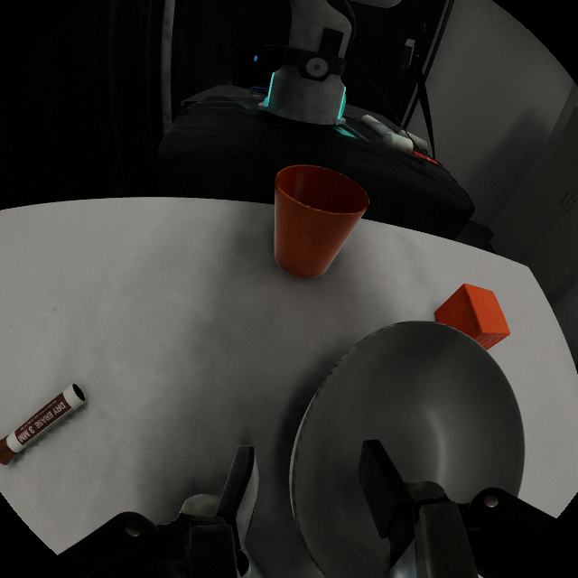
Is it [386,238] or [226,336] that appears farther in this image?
[386,238]

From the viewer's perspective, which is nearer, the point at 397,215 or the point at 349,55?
the point at 397,215

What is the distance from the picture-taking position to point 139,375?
0.487 ft

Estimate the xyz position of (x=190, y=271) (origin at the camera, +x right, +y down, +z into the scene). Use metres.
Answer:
(-0.092, -0.016, 0.213)

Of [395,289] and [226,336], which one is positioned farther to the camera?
[395,289]

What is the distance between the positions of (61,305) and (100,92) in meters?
1.03

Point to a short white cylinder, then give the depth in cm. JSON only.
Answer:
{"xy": [404, 144], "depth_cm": 39.2}

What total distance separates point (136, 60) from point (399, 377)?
4.883ft

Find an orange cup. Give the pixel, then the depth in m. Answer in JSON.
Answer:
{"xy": [301, 192], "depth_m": 0.220}

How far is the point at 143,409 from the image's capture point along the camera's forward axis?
0.14m

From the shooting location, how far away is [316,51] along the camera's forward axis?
270mm

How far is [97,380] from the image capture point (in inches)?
5.34

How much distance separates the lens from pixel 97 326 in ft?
0.53

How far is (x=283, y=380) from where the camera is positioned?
0.558 feet

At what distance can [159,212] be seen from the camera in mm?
255

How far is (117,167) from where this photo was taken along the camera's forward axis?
85.9 cm

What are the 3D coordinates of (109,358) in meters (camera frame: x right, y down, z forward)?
(-0.140, 0.055, 0.149)

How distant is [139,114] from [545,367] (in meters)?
1.72

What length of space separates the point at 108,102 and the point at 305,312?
3.869 ft
